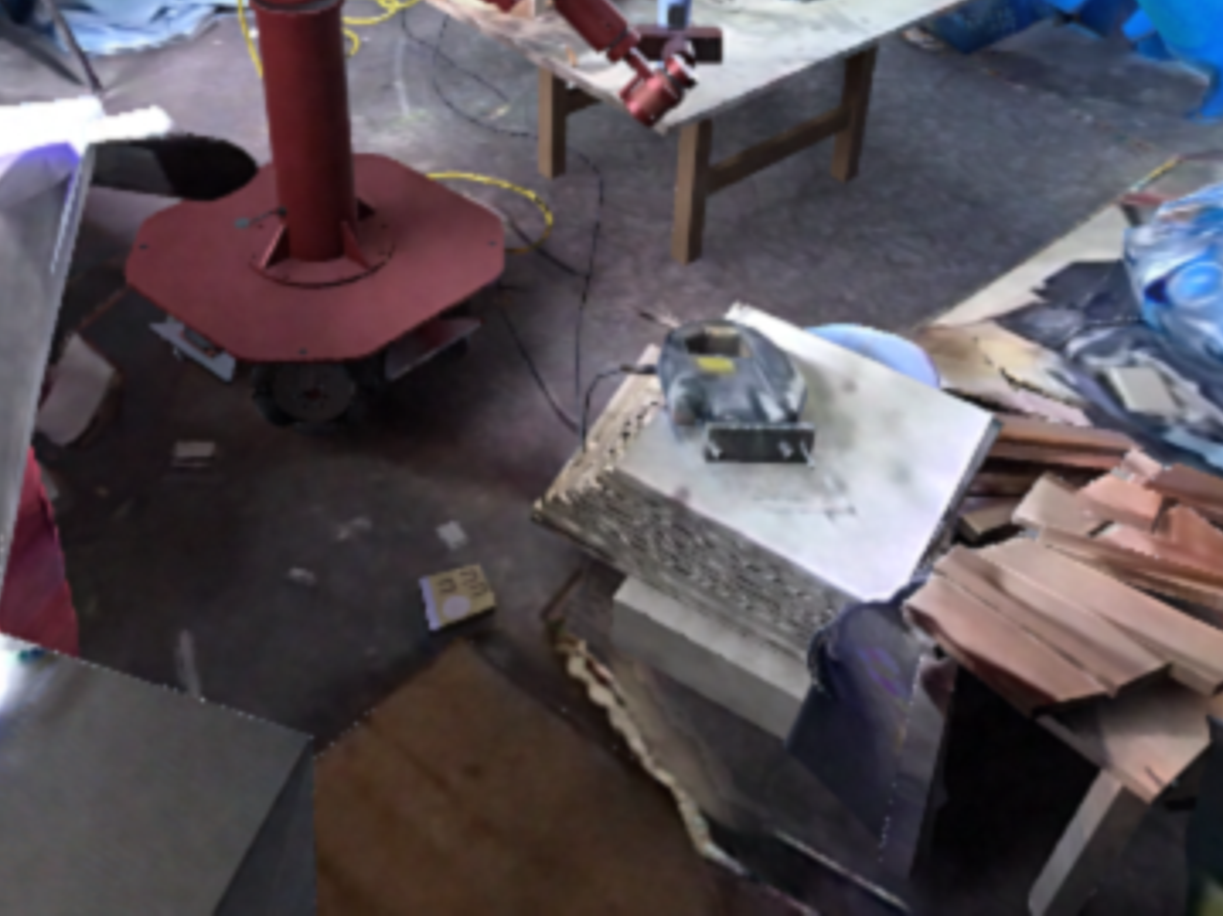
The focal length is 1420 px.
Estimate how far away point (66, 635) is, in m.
1.796
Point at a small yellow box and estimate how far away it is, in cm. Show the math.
Pixel: (458, 587)
Endpoints: (422, 609), (490, 592)
Apparent span = sqrt((490 - 422)^2 + (609 - 592)^2) = 70 px
Actual span: about 10.1 cm
Distance = focal length * actual span / apparent span = 1420 * 10.1 / 70 = 204.9 cm
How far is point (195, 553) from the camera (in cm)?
216.8
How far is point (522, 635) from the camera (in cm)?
208.4
